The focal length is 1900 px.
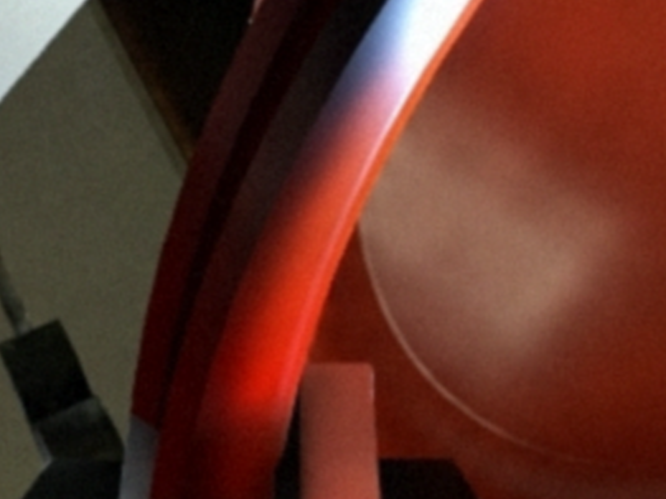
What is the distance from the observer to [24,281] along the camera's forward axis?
4.881 feet

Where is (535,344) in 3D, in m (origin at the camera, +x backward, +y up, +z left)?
(-0.189, -0.009, -0.020)

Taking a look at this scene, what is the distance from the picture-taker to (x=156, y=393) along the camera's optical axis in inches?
4.73

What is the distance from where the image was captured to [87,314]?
152.9 cm

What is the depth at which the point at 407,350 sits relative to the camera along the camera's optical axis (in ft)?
0.601

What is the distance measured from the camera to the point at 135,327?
1.553 m

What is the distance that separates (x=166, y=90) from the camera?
0.734 m

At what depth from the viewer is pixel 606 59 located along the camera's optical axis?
173mm

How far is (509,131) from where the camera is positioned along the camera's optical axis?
0.173 meters

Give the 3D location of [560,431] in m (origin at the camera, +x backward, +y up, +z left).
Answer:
(-0.196, -0.019, -0.023)

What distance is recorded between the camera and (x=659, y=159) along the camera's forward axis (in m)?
0.181

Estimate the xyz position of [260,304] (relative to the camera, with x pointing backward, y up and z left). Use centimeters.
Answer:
(-10.8, -0.3, 0.4)
